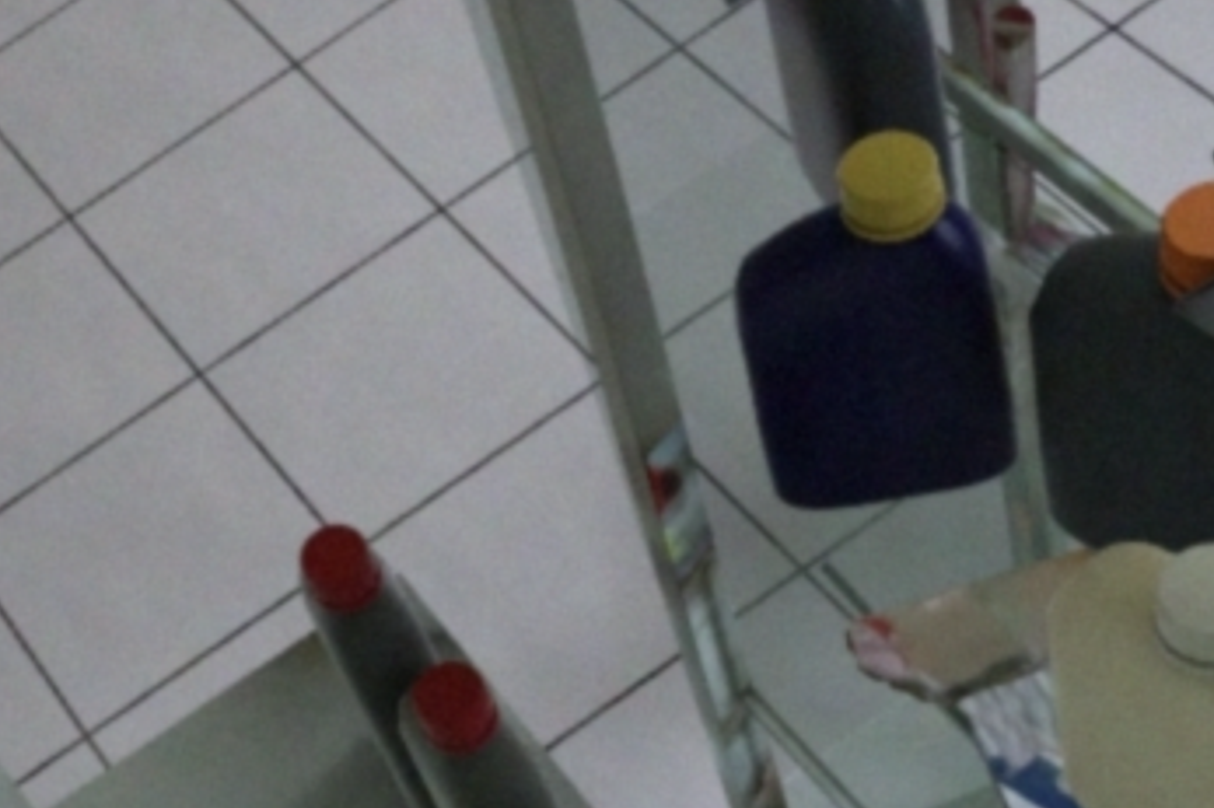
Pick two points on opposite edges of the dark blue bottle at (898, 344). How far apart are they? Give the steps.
Physical span ≈ 11.7 cm
Edge pixels: (745, 373), (1000, 326)
Span in the image = √((1000 − 745)² + (373 − 326)²) = 259 px
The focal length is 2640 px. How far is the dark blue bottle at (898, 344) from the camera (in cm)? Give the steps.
Depth = focal length × physical span / span in the image = 2640 × 11.7 / 259 = 119.3 cm
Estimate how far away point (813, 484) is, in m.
1.307
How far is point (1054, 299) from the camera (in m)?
1.138
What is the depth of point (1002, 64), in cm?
146.3
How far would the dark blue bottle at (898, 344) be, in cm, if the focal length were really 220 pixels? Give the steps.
Depth = focal length × physical span / span in the image = 220 × 11.7 / 259 = 9.9 cm
